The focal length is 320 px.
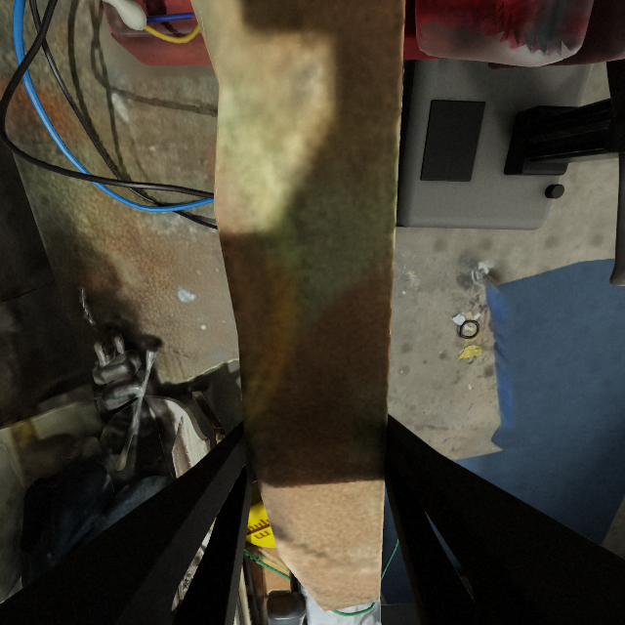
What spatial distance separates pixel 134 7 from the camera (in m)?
0.121

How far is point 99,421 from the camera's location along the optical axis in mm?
278

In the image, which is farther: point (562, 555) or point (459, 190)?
point (459, 190)

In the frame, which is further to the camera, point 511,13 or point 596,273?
point 596,273

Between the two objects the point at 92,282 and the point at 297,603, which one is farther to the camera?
the point at 297,603

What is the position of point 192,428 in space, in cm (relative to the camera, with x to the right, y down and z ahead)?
(-9.0, 8.7, 23.7)

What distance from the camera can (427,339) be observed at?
4.364ft

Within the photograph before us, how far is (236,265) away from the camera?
0.076 meters

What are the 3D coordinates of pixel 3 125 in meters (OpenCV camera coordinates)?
(-0.133, -0.081, 0.136)

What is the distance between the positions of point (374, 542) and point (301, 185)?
0.407ft

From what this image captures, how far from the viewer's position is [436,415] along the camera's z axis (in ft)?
4.852

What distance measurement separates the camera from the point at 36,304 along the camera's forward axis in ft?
0.950

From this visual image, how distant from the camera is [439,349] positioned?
1349 millimetres

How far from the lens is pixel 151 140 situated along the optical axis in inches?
8.51

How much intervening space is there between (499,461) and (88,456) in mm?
1868

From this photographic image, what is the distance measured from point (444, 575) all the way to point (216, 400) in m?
0.250

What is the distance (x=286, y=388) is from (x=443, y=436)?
1.676 m

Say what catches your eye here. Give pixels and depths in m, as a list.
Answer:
- black wire (26,61): 0.147 m
- long blue wire (62,145): 0.185 m
- wooden board strip (305,404): 0.092 m
